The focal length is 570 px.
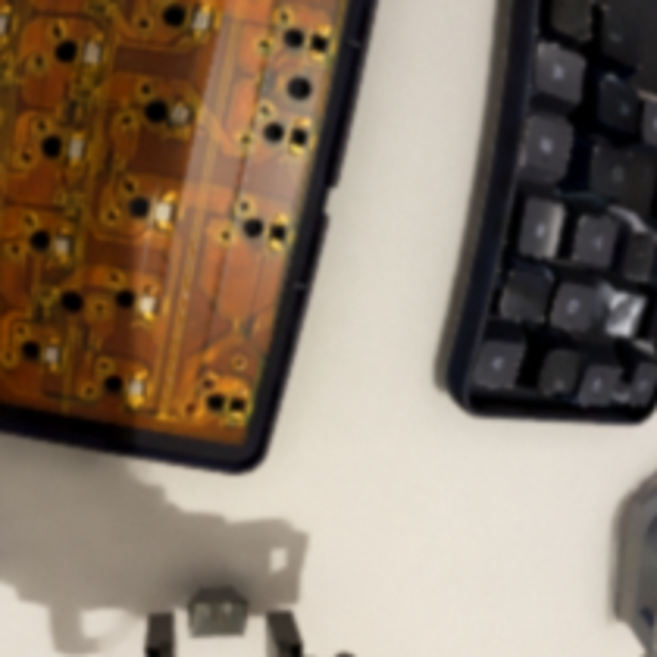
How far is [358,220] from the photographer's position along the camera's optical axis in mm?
134

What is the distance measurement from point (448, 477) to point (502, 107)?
0.106 meters

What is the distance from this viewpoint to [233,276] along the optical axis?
112mm

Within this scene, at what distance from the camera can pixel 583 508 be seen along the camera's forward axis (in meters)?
0.192

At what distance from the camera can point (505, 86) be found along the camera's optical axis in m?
0.125

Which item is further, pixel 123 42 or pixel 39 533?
pixel 39 533

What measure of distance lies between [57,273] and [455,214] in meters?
0.094

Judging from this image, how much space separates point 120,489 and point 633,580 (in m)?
0.209

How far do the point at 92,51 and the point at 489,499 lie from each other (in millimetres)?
167

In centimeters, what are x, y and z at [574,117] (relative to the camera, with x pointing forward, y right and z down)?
(13.3, 6.6, -5.5)

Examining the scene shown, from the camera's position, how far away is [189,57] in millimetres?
96

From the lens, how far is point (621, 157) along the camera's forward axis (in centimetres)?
13.3

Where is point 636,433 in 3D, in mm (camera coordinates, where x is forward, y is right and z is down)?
(185, 114, 34)

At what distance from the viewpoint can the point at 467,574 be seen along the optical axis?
18.9 cm

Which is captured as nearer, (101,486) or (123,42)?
(123,42)

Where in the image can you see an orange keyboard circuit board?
(95, 92)

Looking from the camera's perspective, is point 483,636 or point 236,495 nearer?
point 236,495

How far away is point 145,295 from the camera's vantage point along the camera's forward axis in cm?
10.9
